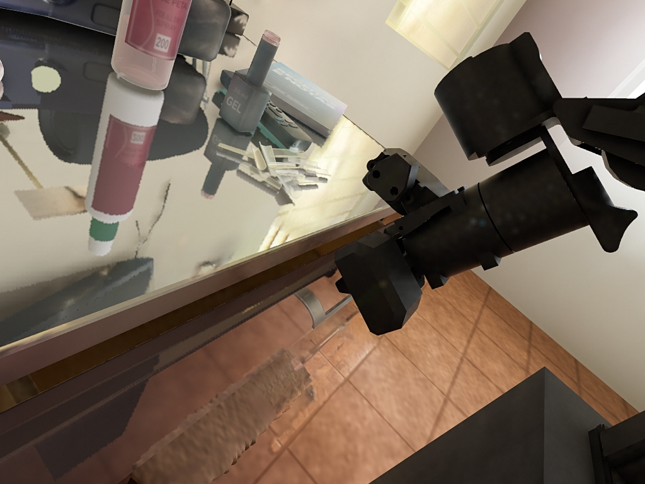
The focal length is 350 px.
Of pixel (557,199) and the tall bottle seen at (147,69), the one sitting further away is the tall bottle seen at (147,69).
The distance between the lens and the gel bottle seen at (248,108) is 33.3 centimetres.
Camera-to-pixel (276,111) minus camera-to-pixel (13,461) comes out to 26.4 centimetres.
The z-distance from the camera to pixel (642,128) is 17.3 centimetres.
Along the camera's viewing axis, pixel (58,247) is 15.9 centimetres out.
